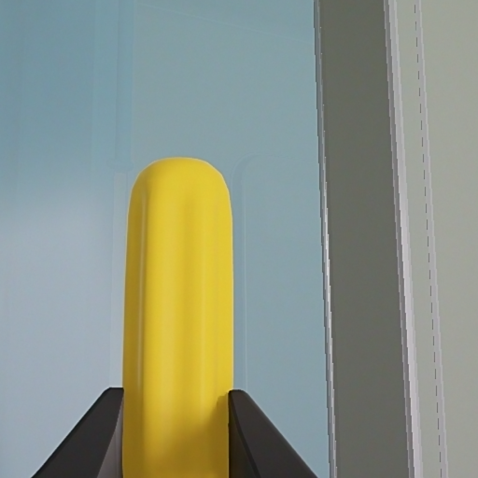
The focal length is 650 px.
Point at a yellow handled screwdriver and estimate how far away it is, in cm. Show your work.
Position in the image: (161, 225)
Endpoints: (123, 317), (233, 317)
Apparent size = 233 - 123 = 110 px
Physical size: about 1.8 cm
Depth = focal length * physical size / apparent size = 650 * 1.8 / 110 = 10.6 cm
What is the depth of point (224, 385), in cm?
10.5
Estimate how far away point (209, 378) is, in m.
0.101
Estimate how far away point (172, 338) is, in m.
0.102
